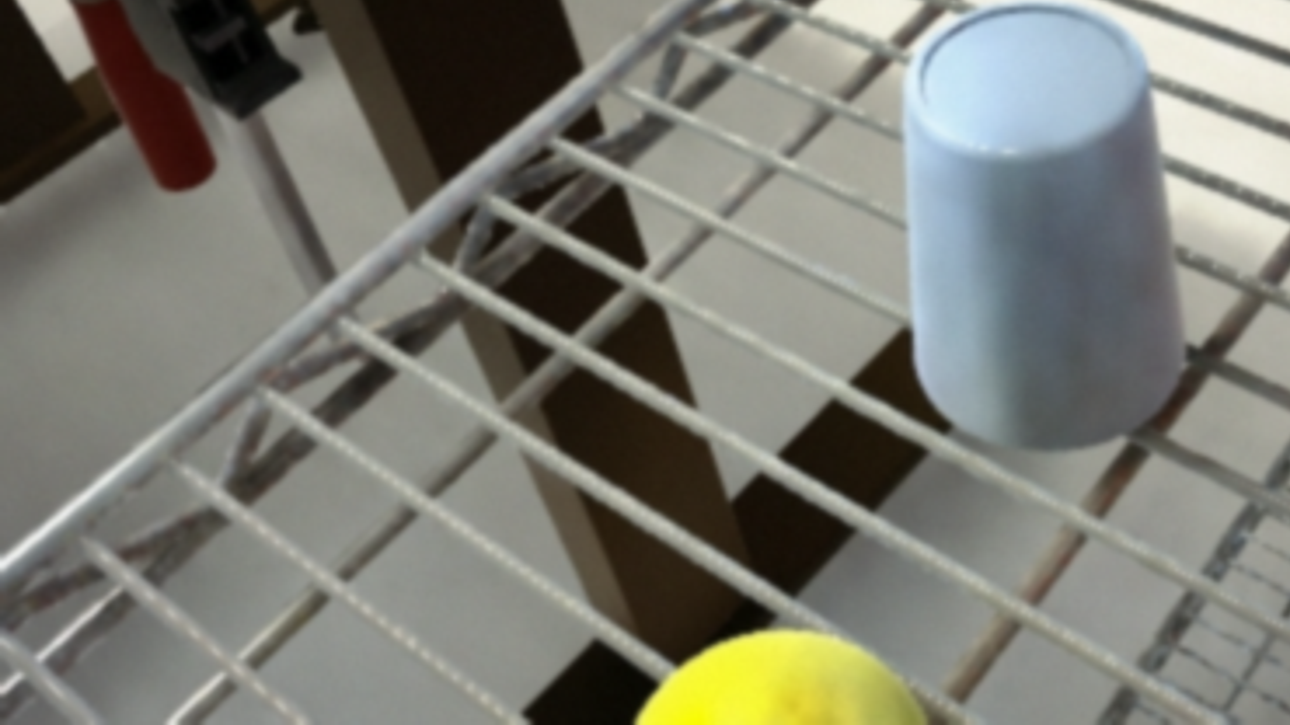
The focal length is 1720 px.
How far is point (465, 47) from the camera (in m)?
0.68
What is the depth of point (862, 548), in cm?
112.4
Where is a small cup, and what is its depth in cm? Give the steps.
Position in the image: (1065, 360)
Opposite edges: (1030, 0), (1055, 452)
Span in the image = sqrt((1055 - 1030)^2 + (452 - 0)^2) = 453 px
Real span ≈ 7.7 cm
Depth = focal length * real span / span in the image = 1720 * 7.7 / 453 = 29.2 cm
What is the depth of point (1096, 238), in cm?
26.6
